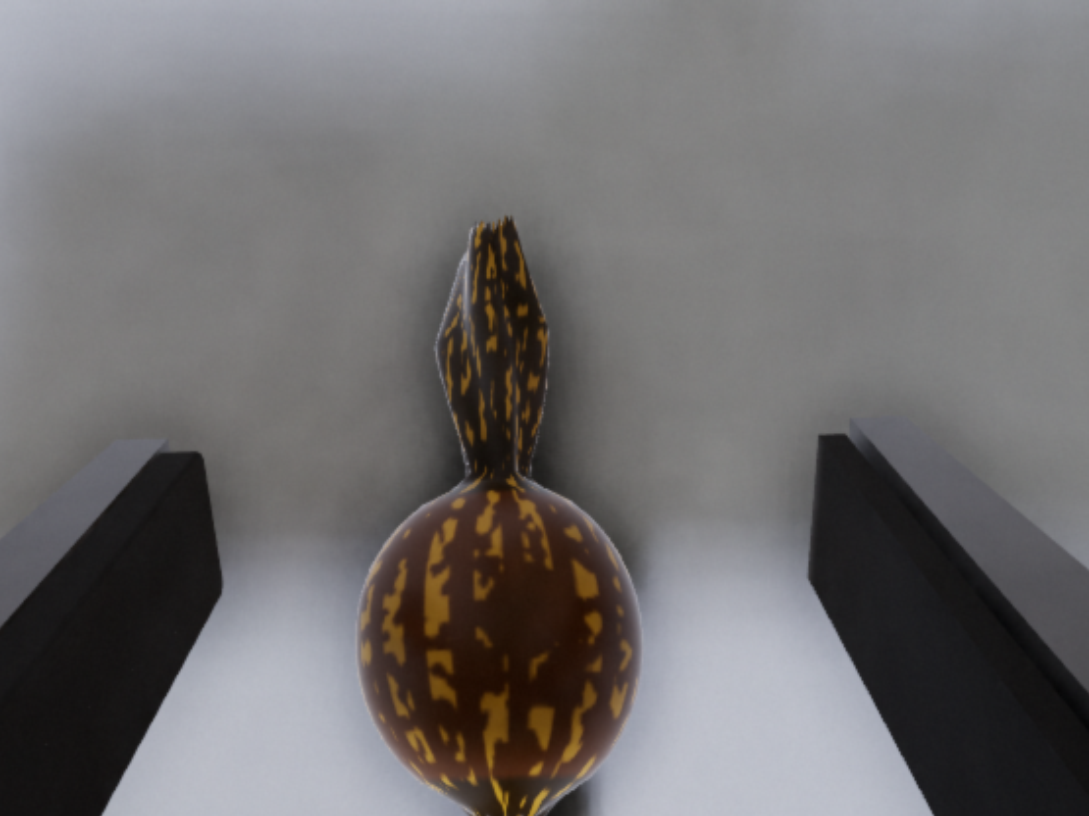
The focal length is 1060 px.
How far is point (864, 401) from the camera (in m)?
0.11
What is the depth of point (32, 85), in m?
0.12
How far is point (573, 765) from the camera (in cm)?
8.2
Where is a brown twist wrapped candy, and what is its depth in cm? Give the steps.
Position in the image: (495, 681)
Edges: (355, 635), (616, 551)
Apparent size = sqrt((616 - 355)^2 + (635 - 551)^2) = 274 px
True size ≈ 2.2 cm
Depth = focal length * true size / apparent size = 1060 * 2.2 / 274 = 8.5 cm
